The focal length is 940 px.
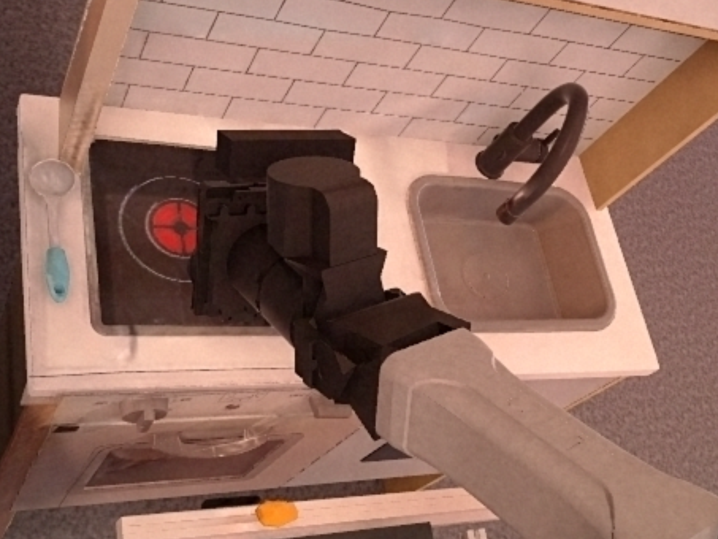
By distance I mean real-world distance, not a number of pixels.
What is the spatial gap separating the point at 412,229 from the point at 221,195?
347 millimetres

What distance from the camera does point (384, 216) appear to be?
0.961m

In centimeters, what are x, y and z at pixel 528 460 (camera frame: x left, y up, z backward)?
(-8.0, -9.0, -43.8)

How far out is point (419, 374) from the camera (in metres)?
0.488

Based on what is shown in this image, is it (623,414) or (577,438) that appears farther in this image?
(623,414)

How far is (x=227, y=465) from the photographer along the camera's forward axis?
1088 millimetres

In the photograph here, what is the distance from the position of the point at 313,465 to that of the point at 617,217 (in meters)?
1.177

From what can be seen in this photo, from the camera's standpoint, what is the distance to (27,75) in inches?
63.43

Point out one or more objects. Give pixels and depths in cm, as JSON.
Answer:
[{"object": "toy oven", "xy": [238, 449], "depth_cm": 93.9}]

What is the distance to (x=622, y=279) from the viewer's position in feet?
3.506

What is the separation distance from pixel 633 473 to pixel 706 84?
0.646 meters

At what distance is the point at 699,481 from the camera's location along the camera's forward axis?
6.047 ft

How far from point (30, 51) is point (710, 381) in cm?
149.9

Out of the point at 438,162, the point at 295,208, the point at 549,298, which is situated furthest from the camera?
the point at 549,298

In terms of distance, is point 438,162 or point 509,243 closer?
point 438,162

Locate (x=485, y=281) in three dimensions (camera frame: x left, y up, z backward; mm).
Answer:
(-145, -14, -1065)

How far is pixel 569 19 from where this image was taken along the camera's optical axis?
885 millimetres

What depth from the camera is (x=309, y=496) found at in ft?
4.860
